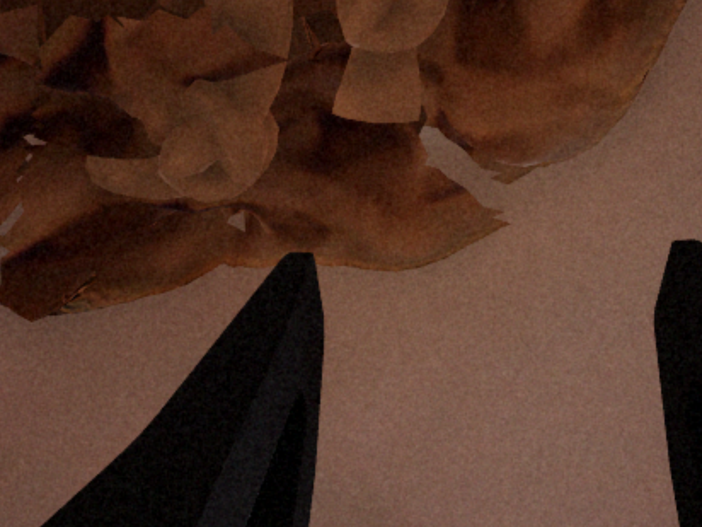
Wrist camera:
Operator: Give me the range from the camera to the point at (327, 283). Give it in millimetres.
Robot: 238 millimetres
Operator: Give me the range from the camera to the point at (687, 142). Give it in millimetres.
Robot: 168 millimetres
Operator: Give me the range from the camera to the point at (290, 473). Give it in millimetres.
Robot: 90 millimetres
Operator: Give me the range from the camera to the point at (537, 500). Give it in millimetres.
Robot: 169 millimetres
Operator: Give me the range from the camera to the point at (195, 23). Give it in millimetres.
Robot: 167 millimetres
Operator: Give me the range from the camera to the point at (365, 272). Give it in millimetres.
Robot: 235 millimetres
